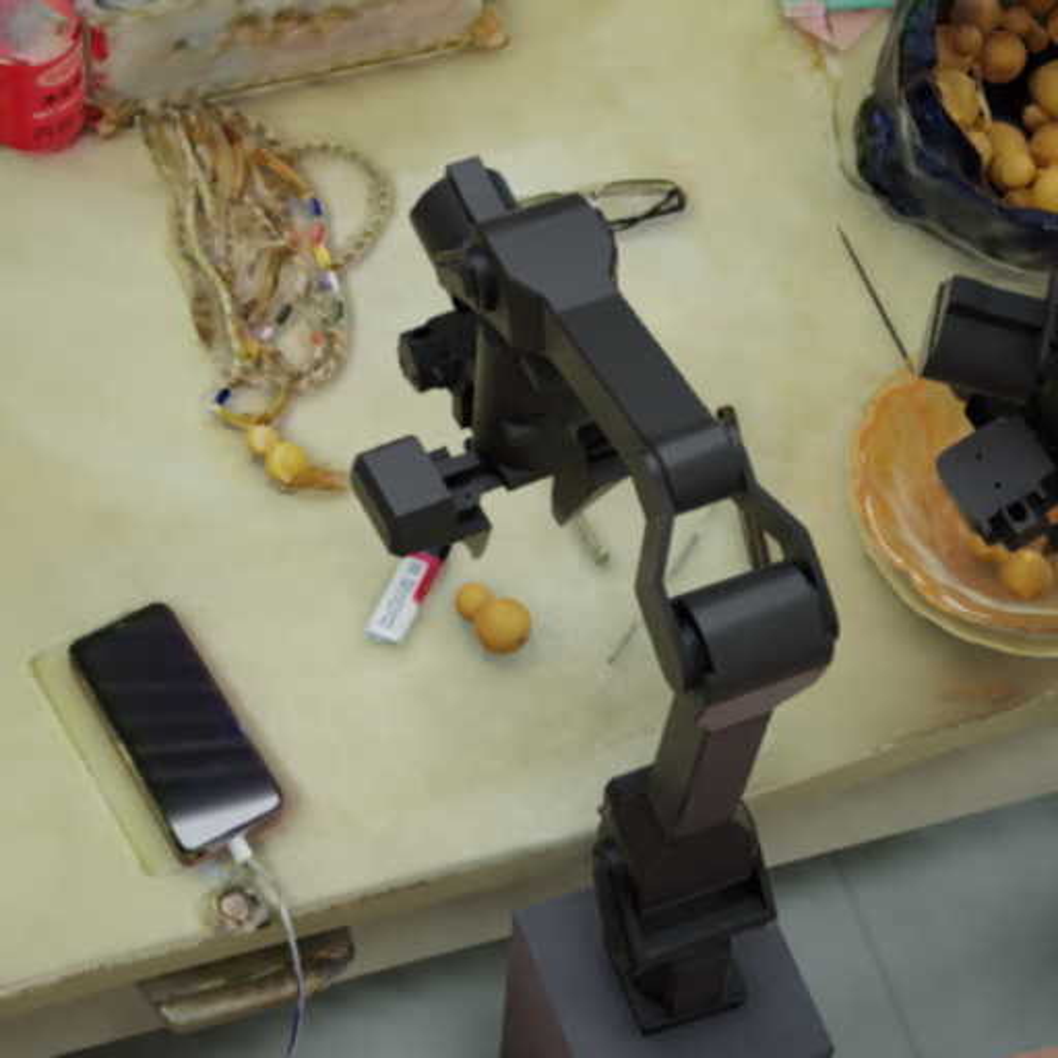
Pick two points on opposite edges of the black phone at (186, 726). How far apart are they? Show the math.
Real span ≈ 7.1 cm
Opposite edges: (122, 763), (228, 702)
Span in pixels = √((228 - 122)² + (763 - 702)²) = 122 px
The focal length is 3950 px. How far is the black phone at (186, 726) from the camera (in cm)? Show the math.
Distance = focal length · real span / span in pixels = 3950 · 7.1 / 122 = 229.9 cm
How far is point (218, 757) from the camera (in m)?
2.275
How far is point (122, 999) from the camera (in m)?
2.422
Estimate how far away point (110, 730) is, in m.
2.282
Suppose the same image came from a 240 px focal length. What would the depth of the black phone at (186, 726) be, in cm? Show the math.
Distance = focal length · real span / span in pixels = 240 · 7.1 / 122 = 14.0 cm
